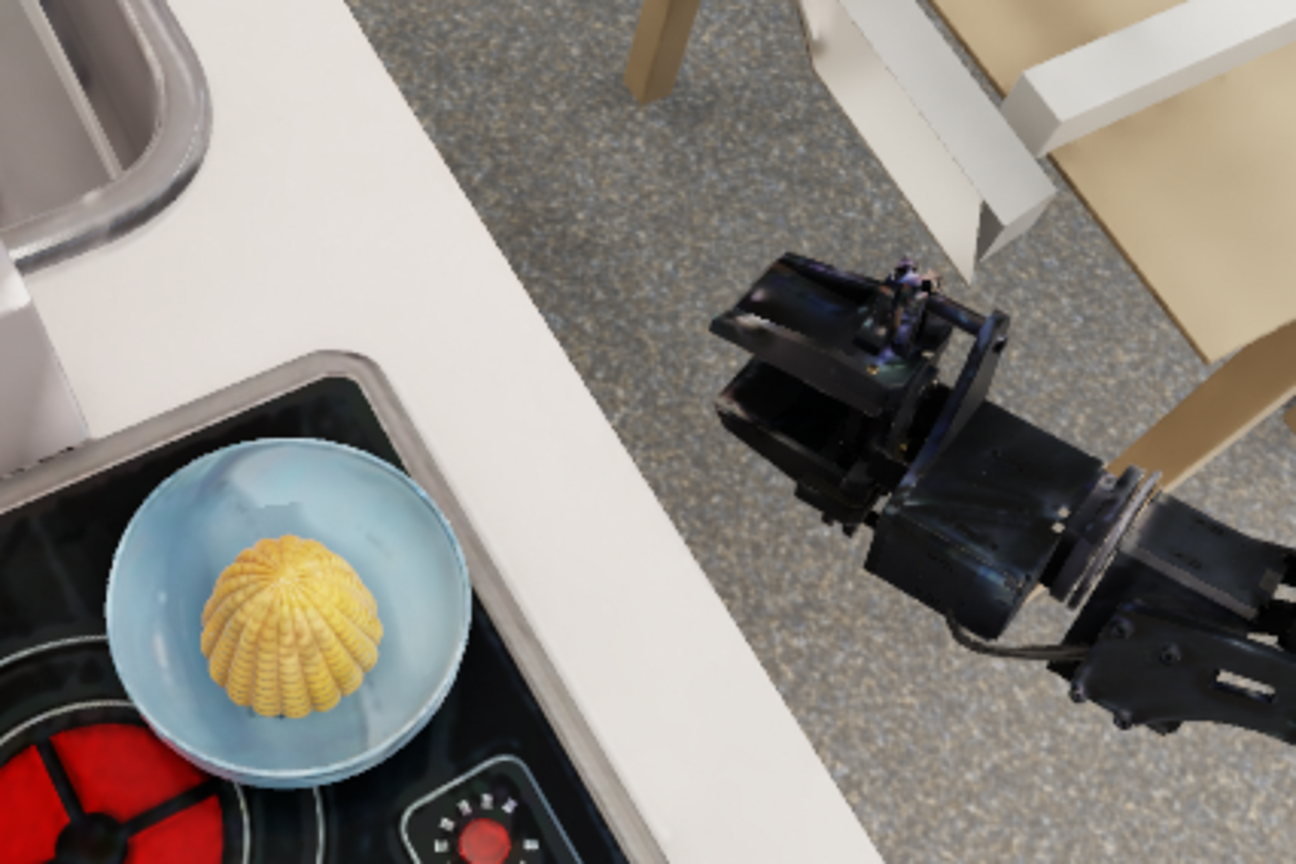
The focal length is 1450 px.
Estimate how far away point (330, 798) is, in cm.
33.0
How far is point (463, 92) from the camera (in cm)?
109.8
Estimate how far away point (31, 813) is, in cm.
32.0
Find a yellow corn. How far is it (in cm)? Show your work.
Position in the image: (281, 652)
Endpoints: (228, 690), (352, 566)
Size in the image = √((352 − 228)² + (690 − 566)²) = 175 px
Real size ≈ 3.8 cm
Distance = focal length × real size ÷ size in the image = 1450 × 3.8 ÷ 175 = 31.5 cm
